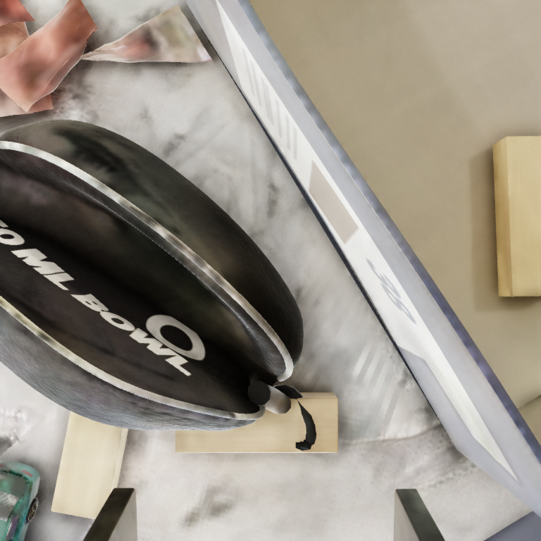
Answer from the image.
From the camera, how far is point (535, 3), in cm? 26.4 cm
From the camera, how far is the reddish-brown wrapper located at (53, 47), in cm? 24.4 cm
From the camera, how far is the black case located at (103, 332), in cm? 19.4 cm
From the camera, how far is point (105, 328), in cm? 19.9 cm
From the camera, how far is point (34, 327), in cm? 17.0 cm
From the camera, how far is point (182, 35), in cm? 25.2 cm
